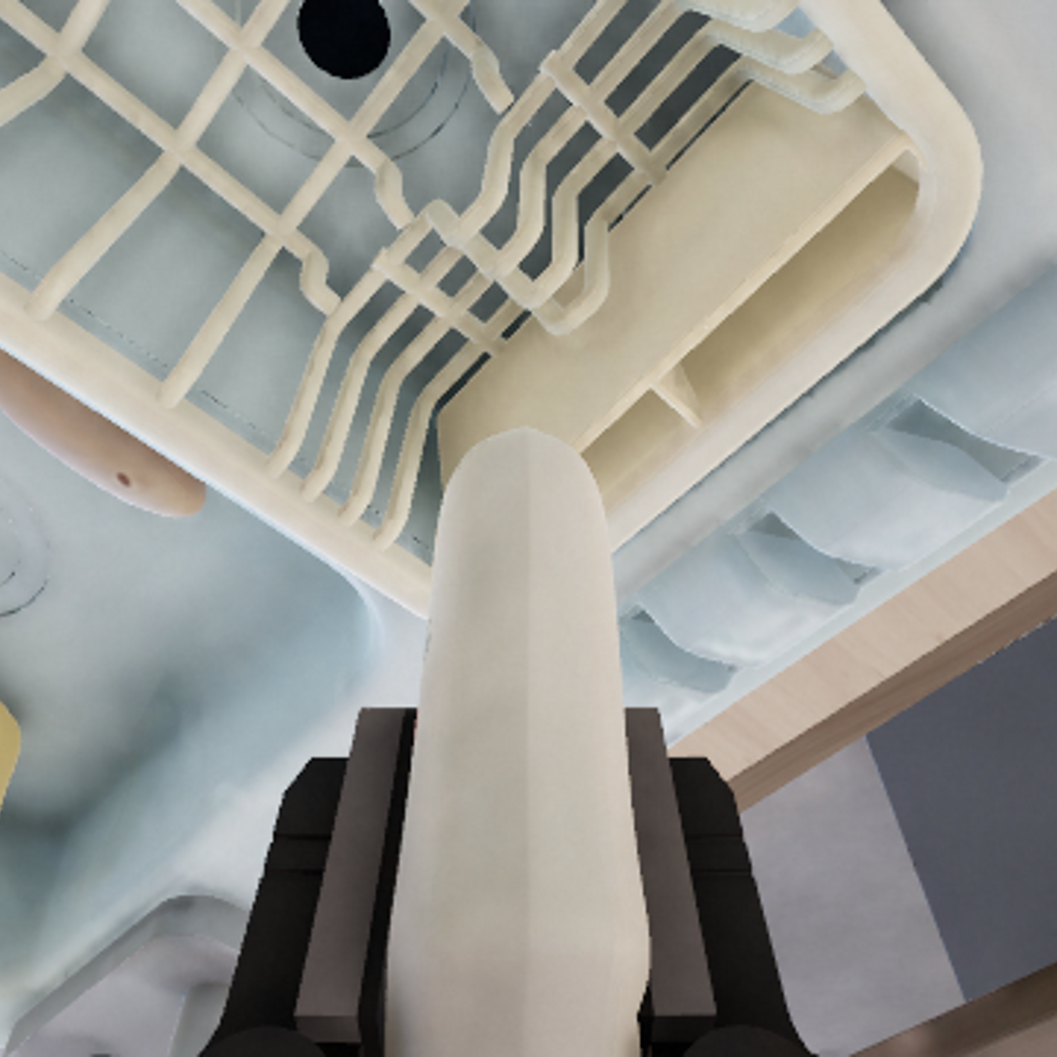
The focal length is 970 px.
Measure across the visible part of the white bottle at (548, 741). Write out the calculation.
Physical size ≈ 2.1 cm
Edge pixels: (414, 741), (625, 741)
Size in pixels = 625 - 414 = 211 px
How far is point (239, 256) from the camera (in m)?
0.21
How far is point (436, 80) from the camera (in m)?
0.20
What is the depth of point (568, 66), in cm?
17.3
